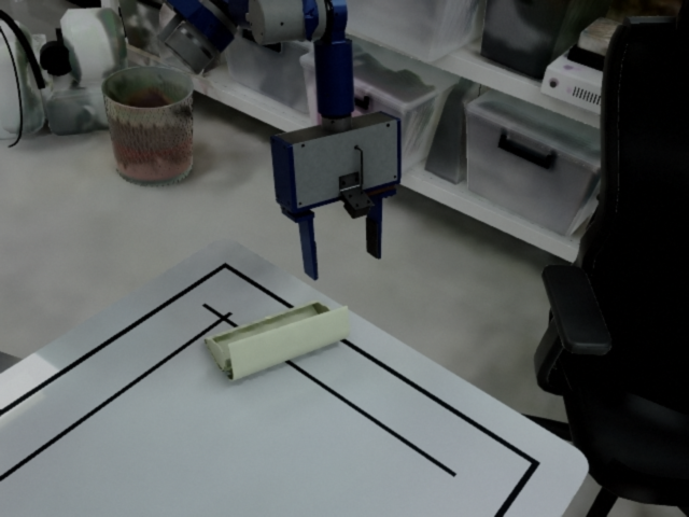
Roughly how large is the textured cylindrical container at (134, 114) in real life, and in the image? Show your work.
Actual size ≈ 40.2 cm
Edge pixels: (147, 65), (147, 186)
Size in pixels = 186 - 65 = 121 px
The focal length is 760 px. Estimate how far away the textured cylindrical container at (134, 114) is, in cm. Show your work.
Distance from the camera = focal length × actual size / size in pixels = 760 × 40.2 / 121 = 252.5 cm
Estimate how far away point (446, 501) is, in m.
0.840
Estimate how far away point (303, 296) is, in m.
1.067
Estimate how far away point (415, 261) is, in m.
2.366
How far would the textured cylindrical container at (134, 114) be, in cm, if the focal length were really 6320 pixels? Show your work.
Distance from the camera = focal length × actual size / size in pixels = 6320 × 40.2 / 121 = 2099.7 cm
